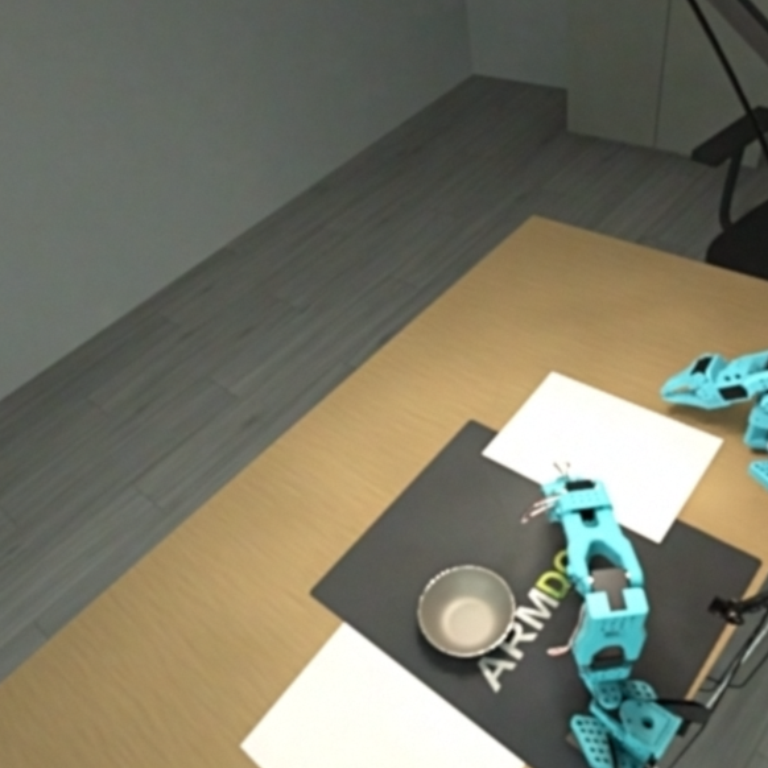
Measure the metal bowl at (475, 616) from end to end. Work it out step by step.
Physical size ~ 12.1 cm
Endpoints: (433, 645), (499, 578)
Apparent size = sqrt((499 - 433)**2 + (645 - 578)**2) = 94 px
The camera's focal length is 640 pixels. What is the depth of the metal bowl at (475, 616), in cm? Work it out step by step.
Distance = focal length * physical size / apparent size = 640 * 12.1 / 94 = 82.4 cm
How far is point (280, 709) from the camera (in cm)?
80.8
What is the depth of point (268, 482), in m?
1.05
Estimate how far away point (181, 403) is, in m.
2.35
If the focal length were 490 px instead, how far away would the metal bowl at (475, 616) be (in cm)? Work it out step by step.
Distance = focal length * physical size / apparent size = 490 * 12.1 / 94 = 63.1 cm
